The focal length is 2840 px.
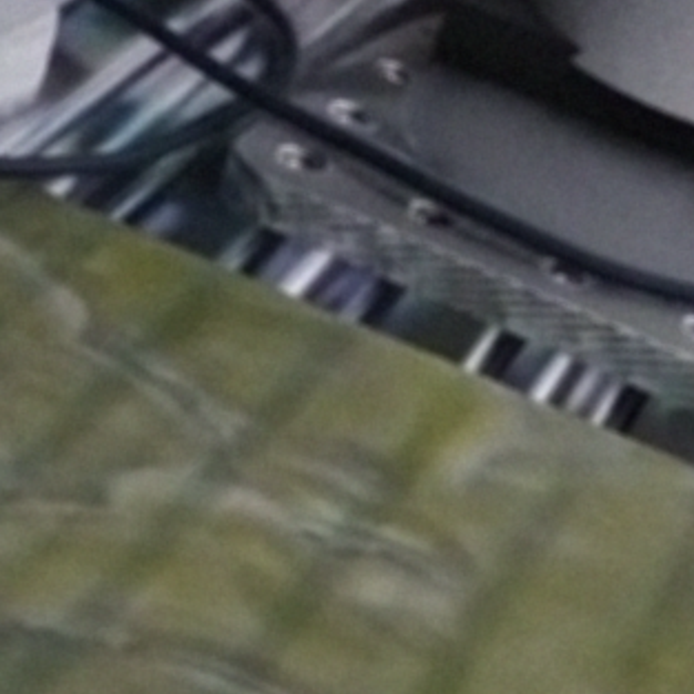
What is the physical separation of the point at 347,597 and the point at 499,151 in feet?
0.851

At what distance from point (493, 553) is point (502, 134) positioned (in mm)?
233

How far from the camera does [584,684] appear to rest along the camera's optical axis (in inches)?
27.89

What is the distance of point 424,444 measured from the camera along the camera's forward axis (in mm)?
787

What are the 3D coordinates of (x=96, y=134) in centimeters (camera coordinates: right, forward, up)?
(-7.9, 89.8, 6.8)

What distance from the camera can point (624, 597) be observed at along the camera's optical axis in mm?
748

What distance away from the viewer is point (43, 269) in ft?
2.662

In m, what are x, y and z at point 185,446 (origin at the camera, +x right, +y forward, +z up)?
(-0.043, 0.751, -0.026)

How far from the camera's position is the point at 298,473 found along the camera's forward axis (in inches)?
29.74

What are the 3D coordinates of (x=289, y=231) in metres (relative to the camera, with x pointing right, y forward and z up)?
(-0.018, 0.874, 0.035)

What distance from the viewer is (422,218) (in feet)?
2.892

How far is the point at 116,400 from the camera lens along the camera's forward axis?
2.497 ft

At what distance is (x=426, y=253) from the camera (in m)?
0.861

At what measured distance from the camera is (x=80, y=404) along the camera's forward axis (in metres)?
0.754
